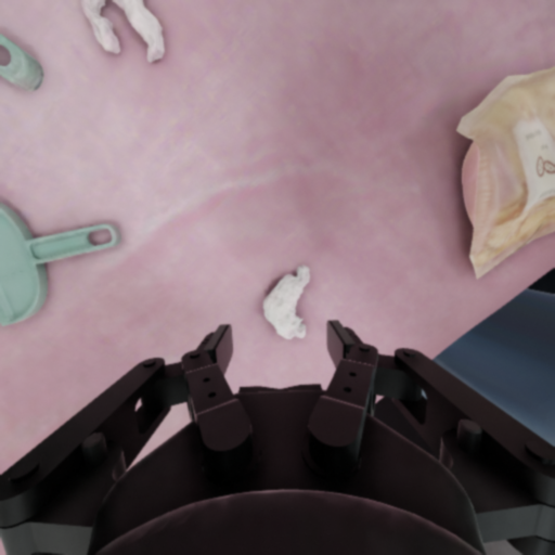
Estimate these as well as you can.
<question>Please say if the crumpled white scrap at pixel column 291, row 292 is on the left or right of the tool.</question>
<answer>Right</answer>
<question>From where the fingers are now, what move reaches the spot at column 491, row 103? Give all three directions. No need to be exact.</question>
<answer>Right by 0.16 metres / up by 0.16 metres / forward by 0.05 metres</answer>
<question>Looking through the wrist camera, do I go up or down to face the crumpled white scrap at pixel column 291, row 292 head-on?</question>
<answer>Up</answer>
<question>With respect to the gripper, is the spot at column 475, row 239 located on the left or on the right?</question>
<answer>Right</answer>
<question>Horizontal and vertical move so the jaws point at the spot at column 489, row 553? No need to be exact.</question>
<answer>Right by 0.19 metres / down by 0.22 metres</answer>
